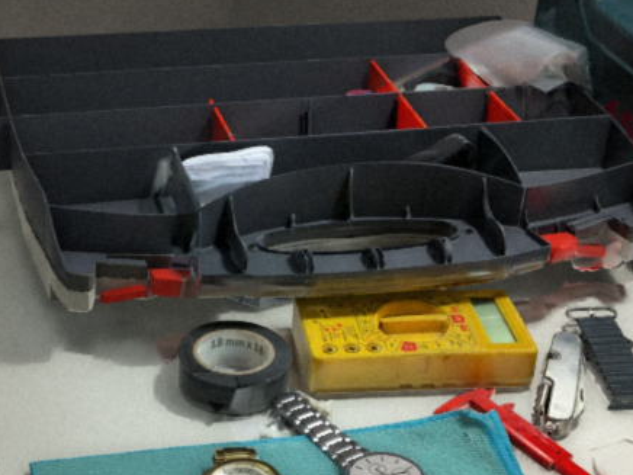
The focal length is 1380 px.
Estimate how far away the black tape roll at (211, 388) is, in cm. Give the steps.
Real span ≈ 6.0 cm
Opposite edges: (177, 368), (291, 368)
Apparent span = 291 - 177 = 114 px
Depth = focal length · real span / apparent span = 1380 · 6.0 / 114 = 72.6 cm
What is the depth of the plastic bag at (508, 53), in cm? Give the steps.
Real span ≈ 9.9 cm
Opposite edges: (445, 48), (587, 61)
Apparent span = √((587 - 445)² + (61 - 48)²) = 143 px
Depth = focal length · real span / apparent span = 1380 · 9.9 / 143 = 95.5 cm
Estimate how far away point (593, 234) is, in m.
0.81
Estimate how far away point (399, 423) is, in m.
0.70
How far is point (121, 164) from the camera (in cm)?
79.7
